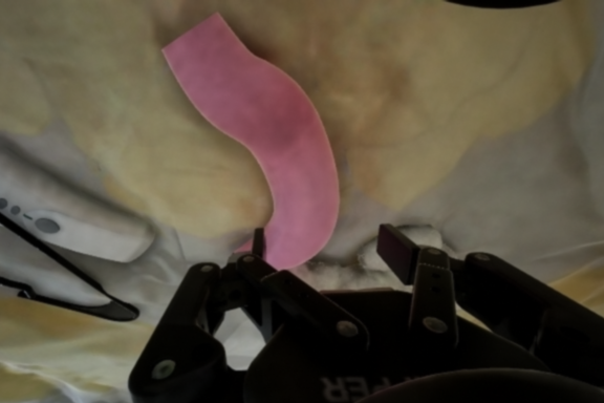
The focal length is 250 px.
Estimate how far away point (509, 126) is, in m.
0.173
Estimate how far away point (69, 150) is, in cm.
18.0
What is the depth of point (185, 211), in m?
0.223
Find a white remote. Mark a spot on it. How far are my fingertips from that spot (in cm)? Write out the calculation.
Where the fingertips would meet: at (319, 234), depth ≈ 17.1 cm
White remote: at (47, 202), depth ≈ 18.3 cm
Forward = object depth - fingertip depth = 18.3 - 17.1 = 1.2 cm
Right of the fingertips ≈ -20.0 cm
Down from the fingertips ≈ -2.3 cm
Total distance = sqrt(forward^2 + right^2 + down^2) = sqrt(1.2^2 + (-20.0)^2 + (-2.3)^2) = 20.2 cm
